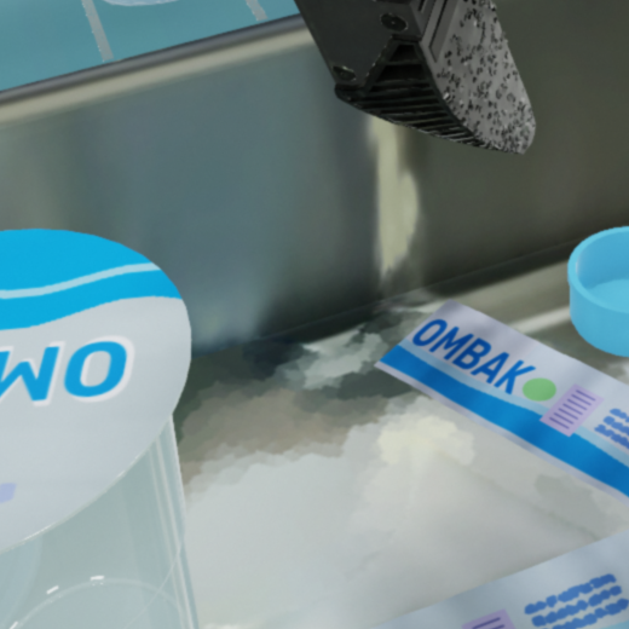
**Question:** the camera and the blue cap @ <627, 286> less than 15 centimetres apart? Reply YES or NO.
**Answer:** NO

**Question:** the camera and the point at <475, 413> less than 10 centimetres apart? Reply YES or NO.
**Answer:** NO

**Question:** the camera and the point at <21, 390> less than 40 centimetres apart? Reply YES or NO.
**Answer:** YES

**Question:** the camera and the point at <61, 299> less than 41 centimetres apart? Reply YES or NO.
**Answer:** YES

